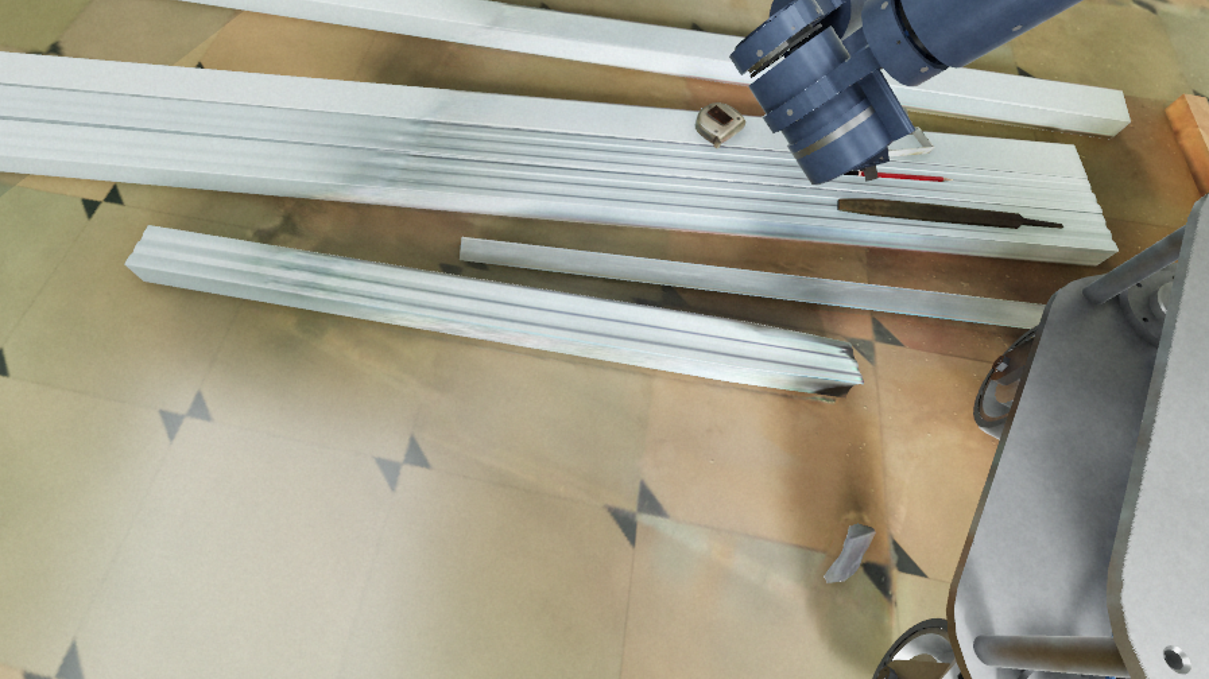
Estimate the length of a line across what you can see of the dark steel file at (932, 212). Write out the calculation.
Actual span: about 33.1 cm
Edge pixels: (837, 204), (1061, 224)
Span in the image = sqrt((1061 - 837)^2 + (224 - 204)^2) = 225 px
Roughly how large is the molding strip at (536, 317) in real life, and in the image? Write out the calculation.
Actual span: about 102.5 cm
Edge pixels: (133, 250), (859, 371)
Span in the image = sqrt((859 - 133)^2 + (371 - 250)^2) = 736 px
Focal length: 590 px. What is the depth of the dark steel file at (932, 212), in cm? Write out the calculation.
Distance from the camera = focal length * actual span / span in the image = 590 * 33.1 / 225 = 86.8 cm
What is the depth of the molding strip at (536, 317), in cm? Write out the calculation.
Distance from the camera = focal length * actual span / span in the image = 590 * 102.5 / 736 = 82.2 cm
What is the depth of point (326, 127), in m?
0.977
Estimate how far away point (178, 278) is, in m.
0.852
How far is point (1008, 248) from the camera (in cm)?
88.4
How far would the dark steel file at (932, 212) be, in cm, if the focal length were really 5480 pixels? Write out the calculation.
Distance from the camera = focal length * actual span / span in the image = 5480 * 33.1 / 225 = 806.2 cm
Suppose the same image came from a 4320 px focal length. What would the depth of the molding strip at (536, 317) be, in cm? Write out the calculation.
Distance from the camera = focal length * actual span / span in the image = 4320 * 102.5 / 736 = 601.6 cm
